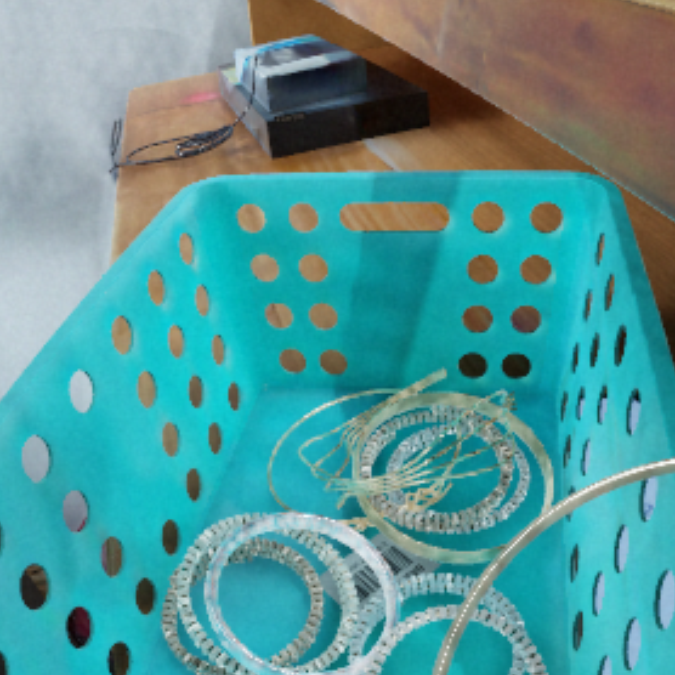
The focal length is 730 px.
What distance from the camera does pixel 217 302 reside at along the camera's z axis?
1.188ft

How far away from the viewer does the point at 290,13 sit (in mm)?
1012

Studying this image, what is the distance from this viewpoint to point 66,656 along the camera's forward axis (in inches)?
8.68

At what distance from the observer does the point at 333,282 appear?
0.36 m

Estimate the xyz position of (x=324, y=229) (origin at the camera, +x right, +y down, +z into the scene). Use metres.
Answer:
(-0.007, -0.052, 0.351)

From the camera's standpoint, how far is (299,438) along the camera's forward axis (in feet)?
1.19

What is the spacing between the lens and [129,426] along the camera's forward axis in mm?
280

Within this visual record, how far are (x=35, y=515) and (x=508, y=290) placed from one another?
234 millimetres

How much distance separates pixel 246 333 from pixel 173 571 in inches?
5.58

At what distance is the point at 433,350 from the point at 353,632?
158 mm

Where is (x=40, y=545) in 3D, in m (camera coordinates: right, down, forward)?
(-0.099, 0.068, 0.220)

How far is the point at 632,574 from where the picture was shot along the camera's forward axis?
18.4 cm

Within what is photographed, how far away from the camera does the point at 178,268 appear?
32.9 centimetres

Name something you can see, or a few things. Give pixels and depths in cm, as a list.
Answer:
- flat black box (387, 100): 69.8 cm
- silver beaded bangle (185, 576): 25.2 cm

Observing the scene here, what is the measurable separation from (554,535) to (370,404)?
0.407 feet
